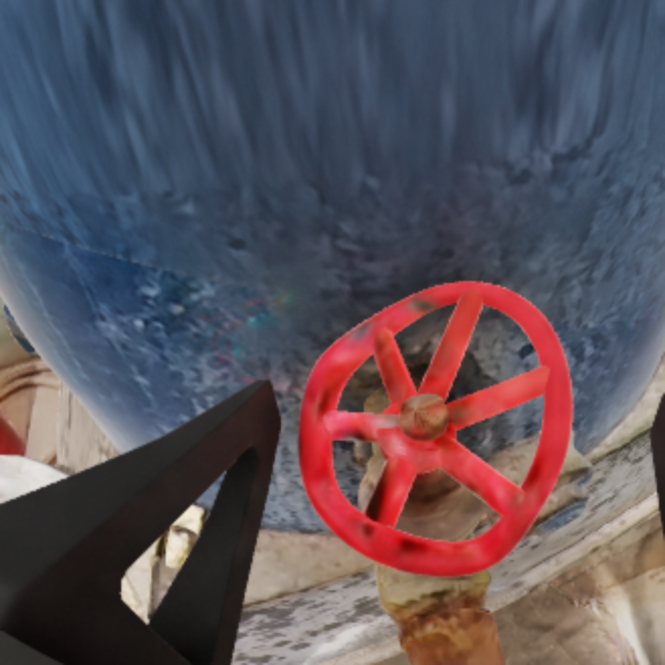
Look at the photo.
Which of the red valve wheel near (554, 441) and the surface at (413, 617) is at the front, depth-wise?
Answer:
the red valve wheel near (554, 441)
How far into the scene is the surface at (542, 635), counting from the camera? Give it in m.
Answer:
approximately 0.593m
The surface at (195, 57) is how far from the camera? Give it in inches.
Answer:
approximately 4.0in
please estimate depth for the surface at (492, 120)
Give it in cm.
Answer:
approximately 11.5cm
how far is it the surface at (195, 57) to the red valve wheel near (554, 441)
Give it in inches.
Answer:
approximately 4.4in
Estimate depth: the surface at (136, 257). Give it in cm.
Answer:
approximately 15.4cm
